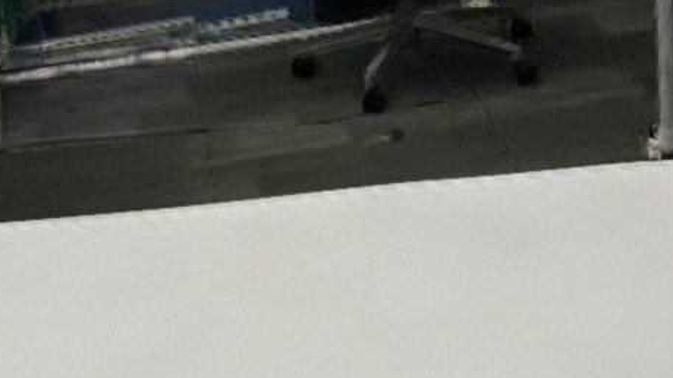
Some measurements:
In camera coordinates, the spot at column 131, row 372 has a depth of 0.494 m.
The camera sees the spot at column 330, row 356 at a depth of 0.489 m.
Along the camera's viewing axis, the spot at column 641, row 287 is 0.511 m out.
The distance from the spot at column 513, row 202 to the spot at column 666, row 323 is 0.113 m.
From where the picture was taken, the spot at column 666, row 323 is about 0.486 m away.
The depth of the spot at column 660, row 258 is 0.529 m.
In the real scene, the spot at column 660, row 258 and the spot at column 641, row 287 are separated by 0.024 m, point to point.
